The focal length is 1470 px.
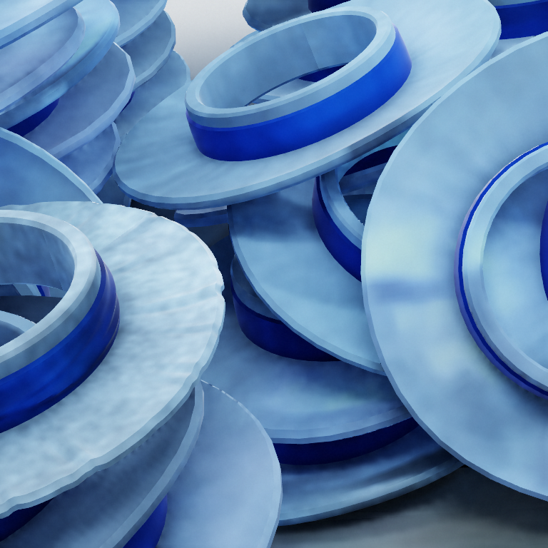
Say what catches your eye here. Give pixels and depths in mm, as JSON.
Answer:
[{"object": "blue flanged ring", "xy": [425, 322], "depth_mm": 415}]

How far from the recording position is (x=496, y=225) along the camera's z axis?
42.7 centimetres

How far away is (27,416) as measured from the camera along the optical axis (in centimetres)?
31.8

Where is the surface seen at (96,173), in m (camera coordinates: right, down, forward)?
(-0.060, -0.034, 0.502)

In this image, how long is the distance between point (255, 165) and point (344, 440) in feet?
0.293

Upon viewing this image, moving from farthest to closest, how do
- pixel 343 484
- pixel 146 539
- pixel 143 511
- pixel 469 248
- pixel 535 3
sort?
pixel 535 3, pixel 343 484, pixel 469 248, pixel 146 539, pixel 143 511

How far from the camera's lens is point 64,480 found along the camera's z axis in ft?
0.973

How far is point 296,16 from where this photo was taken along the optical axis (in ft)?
2.052

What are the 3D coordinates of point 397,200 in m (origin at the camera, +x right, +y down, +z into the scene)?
(0.035, -0.021, 0.418)

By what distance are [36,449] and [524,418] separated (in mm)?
157

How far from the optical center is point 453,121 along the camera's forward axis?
416 millimetres

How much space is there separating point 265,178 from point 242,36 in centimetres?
34.0

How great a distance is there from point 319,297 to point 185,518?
11.2cm

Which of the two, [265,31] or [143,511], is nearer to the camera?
[143,511]

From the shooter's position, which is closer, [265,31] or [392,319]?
[392,319]

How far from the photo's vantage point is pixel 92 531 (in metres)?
0.314

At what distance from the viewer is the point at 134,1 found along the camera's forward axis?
0.636m

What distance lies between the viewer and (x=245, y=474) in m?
0.356
